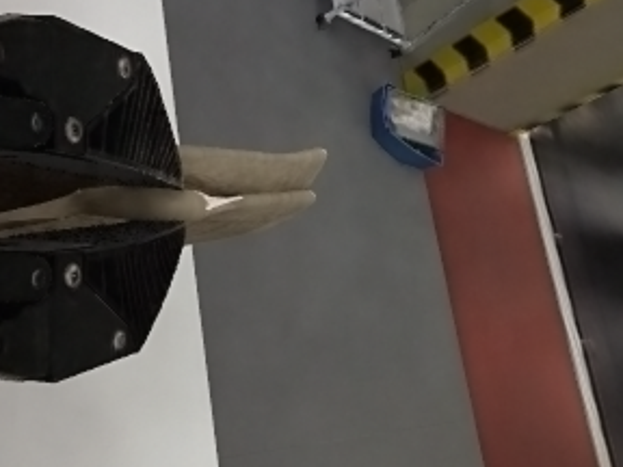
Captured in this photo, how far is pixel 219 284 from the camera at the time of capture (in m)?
1.668

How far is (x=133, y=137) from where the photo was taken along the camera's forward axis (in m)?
0.160

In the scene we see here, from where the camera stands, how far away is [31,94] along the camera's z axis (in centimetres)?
12.4

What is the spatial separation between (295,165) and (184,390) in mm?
404

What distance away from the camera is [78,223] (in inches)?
8.70

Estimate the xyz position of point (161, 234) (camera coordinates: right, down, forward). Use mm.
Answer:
(-38, 1, 179)

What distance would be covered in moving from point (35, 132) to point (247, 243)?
1.649 metres

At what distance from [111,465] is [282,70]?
1688 millimetres

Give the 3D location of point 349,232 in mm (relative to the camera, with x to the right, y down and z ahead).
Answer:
(119, -2, 2052)

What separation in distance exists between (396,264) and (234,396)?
2.561 feet

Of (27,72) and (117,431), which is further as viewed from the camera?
(117,431)

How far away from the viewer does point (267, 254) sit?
1802 millimetres

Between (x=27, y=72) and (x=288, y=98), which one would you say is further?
(x=288, y=98)

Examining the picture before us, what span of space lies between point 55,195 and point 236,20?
1891mm

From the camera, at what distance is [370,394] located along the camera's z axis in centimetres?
188.3

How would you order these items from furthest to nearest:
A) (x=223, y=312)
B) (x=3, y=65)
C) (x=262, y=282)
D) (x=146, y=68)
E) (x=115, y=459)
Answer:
(x=262, y=282), (x=223, y=312), (x=115, y=459), (x=146, y=68), (x=3, y=65)

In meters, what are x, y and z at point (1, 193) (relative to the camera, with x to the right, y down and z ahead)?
(-0.101, -0.013, 0.237)

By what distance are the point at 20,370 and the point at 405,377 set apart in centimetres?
195.6

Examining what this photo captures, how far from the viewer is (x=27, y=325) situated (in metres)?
0.125

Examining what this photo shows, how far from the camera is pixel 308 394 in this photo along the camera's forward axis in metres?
1.734

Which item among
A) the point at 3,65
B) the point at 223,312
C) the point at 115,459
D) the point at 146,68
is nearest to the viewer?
the point at 3,65

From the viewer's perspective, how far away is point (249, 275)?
68.47 inches

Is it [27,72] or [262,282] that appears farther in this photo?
[262,282]
